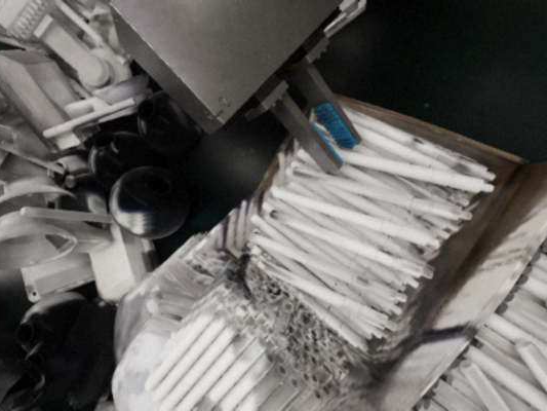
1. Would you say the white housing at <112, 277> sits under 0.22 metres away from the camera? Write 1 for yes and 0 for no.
0
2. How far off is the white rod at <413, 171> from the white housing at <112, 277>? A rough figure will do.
approx. 0.39 metres
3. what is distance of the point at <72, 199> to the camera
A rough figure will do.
approx. 0.32 metres
